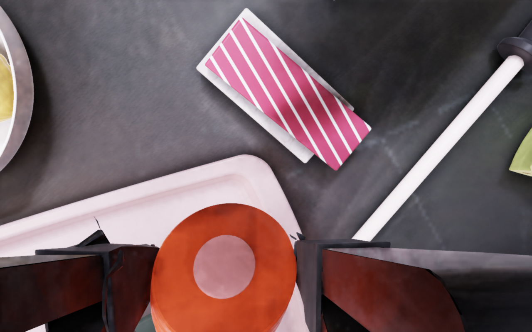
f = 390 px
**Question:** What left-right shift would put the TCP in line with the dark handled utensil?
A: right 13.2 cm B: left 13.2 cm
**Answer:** A

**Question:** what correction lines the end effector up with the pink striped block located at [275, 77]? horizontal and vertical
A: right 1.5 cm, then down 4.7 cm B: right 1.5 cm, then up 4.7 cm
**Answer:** B

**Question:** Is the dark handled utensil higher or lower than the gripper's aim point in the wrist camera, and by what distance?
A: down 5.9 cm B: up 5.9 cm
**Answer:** B

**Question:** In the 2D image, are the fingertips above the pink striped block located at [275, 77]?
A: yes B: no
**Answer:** B

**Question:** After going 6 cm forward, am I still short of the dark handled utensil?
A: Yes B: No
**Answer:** A

